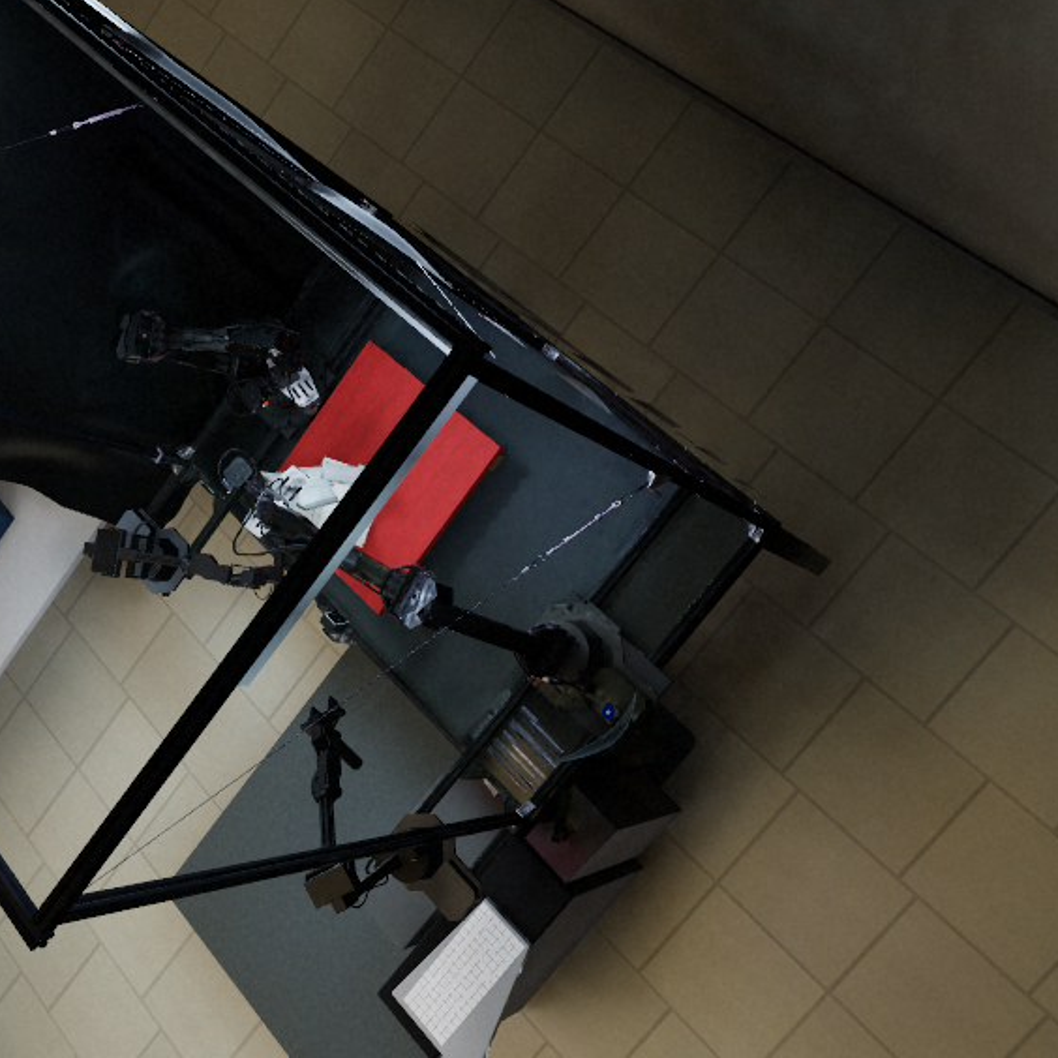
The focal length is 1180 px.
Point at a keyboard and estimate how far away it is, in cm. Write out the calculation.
Position in the image: (488, 942)
Edge pixels: (437, 947), (504, 1014)
Span in pixels = √((504 - 437)² + (1014 - 947)²) = 95 px
True span ≈ 20.7 cm
Depth = focal length × true span / span in pixels = 1180 × 20.7 / 95 = 257.1 cm
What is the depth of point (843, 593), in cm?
287.7
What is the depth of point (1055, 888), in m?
2.594
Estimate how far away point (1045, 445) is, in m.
2.721
